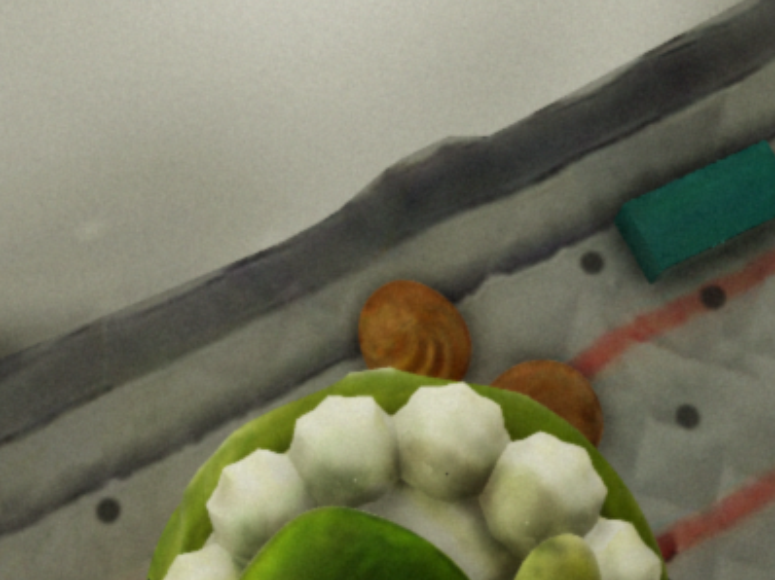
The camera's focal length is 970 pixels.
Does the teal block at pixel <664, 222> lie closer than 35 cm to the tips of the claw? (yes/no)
Yes

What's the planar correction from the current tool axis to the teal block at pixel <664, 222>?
Right 9.8 cm; down 4.9 cm

